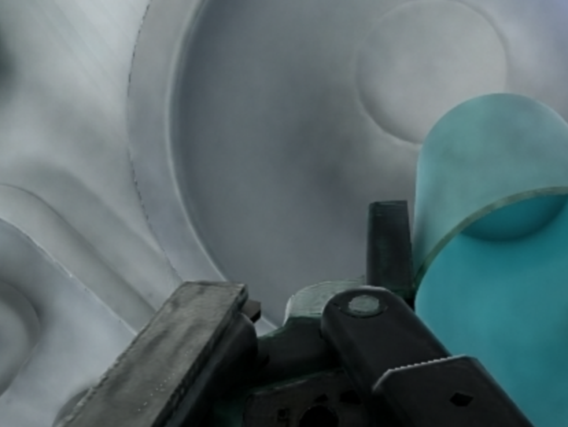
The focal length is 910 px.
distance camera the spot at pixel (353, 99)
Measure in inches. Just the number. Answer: 11.5
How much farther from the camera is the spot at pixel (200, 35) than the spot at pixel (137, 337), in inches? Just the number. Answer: 4.9
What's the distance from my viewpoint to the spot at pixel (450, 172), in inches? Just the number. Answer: 6.5
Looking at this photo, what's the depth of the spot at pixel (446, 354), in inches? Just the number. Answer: 4.3
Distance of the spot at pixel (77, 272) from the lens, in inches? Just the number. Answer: 9.4
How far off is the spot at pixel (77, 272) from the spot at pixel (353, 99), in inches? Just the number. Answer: 4.1
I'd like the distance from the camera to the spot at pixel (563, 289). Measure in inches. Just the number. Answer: 7.4
